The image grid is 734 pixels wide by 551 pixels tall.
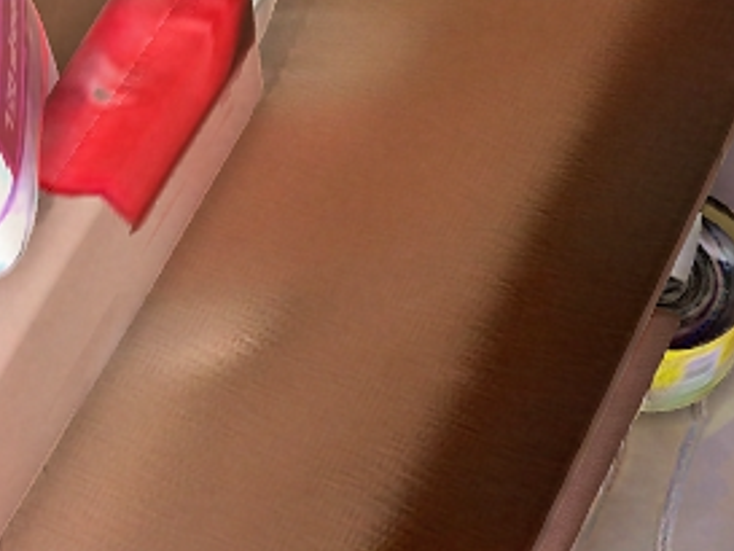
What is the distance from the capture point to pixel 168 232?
63.8 centimetres

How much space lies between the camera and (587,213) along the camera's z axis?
25.74 inches

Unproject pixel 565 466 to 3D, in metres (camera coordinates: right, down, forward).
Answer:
(0.065, 0.063, 0.604)

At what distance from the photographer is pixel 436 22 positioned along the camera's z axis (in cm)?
70.0

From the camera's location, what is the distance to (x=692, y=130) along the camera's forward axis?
67.1 centimetres

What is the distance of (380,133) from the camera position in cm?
67.5

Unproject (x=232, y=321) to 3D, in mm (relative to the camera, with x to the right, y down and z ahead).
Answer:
(-47, 16, 636)

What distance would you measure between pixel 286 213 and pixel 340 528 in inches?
4.89

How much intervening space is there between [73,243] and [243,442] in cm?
9.3

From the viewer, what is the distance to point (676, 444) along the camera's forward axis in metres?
1.32

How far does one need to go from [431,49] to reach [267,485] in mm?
189

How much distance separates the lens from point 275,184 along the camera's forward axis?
66.5 centimetres

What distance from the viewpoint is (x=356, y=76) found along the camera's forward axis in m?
0.69

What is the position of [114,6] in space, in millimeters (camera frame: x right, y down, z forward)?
(-85, -91, 607)

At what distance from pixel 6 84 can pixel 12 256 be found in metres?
0.06

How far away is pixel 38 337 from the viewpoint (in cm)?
56.8
